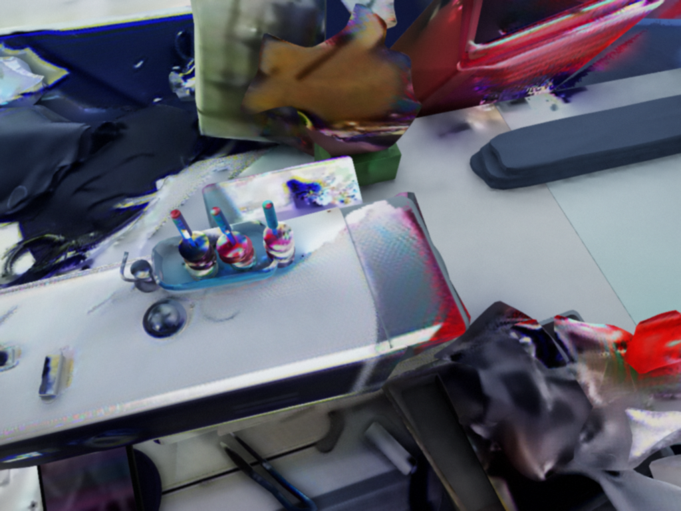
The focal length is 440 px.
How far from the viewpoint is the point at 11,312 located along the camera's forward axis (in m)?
0.303

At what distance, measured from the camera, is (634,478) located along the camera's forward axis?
1.303 ft

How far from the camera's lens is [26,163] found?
0.599m

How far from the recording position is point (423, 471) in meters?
0.469

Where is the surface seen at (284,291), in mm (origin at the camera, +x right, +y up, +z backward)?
(-41, -26, -322)

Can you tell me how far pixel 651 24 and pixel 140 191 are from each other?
3.404ft

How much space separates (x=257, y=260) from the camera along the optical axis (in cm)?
32.9

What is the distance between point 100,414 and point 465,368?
0.346 metres

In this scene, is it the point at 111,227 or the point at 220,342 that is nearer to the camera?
the point at 220,342

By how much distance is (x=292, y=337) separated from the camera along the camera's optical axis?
1.001 ft

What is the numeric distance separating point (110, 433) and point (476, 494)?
0.362 metres

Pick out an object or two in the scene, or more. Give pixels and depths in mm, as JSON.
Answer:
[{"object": "dark blue thread snips", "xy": [260, 481], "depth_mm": 449}, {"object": "dark grey fabric", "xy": [142, 167], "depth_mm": 641}]

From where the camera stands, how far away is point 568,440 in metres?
0.430

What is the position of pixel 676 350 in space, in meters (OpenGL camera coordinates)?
(0.300, -0.085, -0.394)

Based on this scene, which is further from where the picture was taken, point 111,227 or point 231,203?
point 111,227

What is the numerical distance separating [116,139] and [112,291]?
16.37 inches

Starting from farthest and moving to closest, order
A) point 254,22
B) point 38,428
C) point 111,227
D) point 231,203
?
point 111,227 → point 254,22 → point 231,203 → point 38,428

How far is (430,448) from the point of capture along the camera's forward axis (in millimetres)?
479
